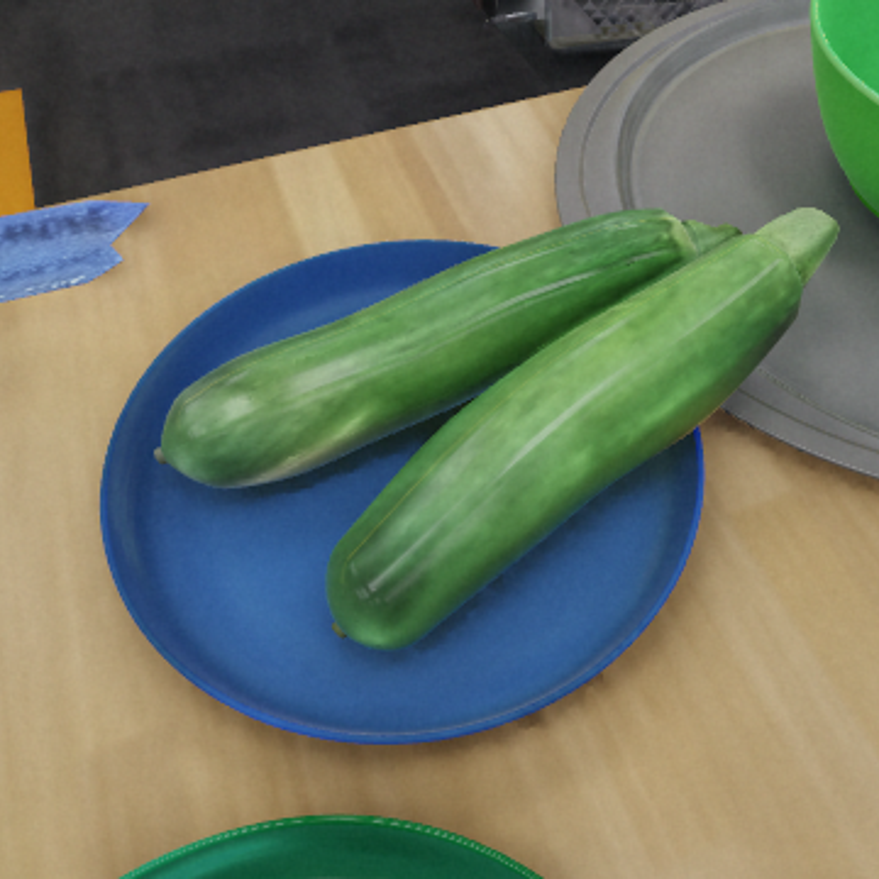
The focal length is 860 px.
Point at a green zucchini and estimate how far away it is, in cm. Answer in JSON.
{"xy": [592, 435], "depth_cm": 23.9}
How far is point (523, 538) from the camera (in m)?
0.24
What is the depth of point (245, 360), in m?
0.26
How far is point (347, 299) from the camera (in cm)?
32.6
